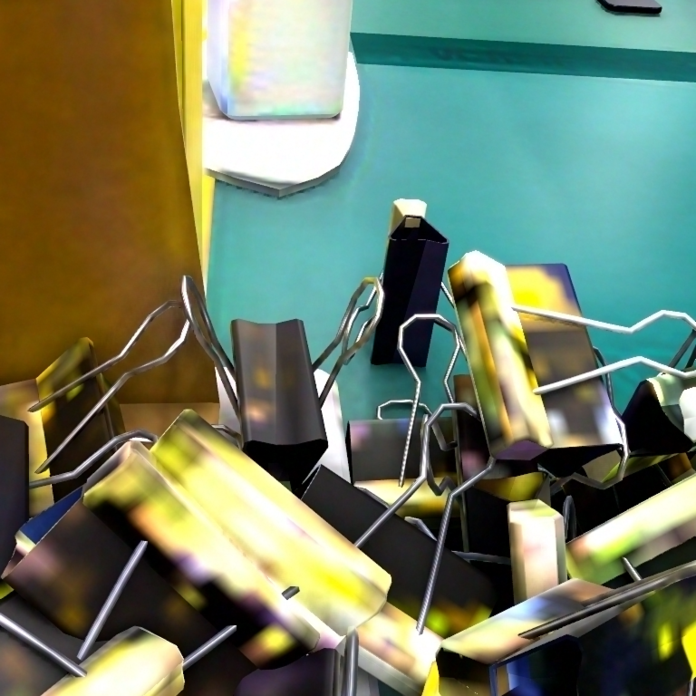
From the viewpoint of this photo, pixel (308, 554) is 5.9 inches away.
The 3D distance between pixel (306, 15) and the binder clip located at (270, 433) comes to 9.8 inches.
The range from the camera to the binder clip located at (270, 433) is 7.7 inches.
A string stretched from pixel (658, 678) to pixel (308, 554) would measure 2.2 inches.
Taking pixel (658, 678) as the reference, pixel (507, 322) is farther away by 1.8 inches.
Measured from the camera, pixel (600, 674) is 5.4 inches away.
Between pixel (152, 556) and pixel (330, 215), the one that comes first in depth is pixel (152, 556).
